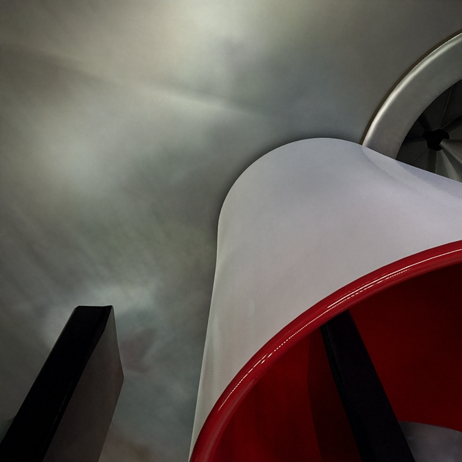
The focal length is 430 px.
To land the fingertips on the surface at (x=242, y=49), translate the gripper 0.8 cm right, 5.2 cm up and 8.5 cm forward.
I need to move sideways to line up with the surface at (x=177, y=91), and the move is 1.5 cm left.
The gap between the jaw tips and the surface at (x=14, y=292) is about 12.1 cm.
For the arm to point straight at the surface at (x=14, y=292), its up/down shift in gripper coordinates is 4.0 cm down.
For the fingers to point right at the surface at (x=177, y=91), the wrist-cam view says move up.
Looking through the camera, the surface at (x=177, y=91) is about 14.9 cm away.
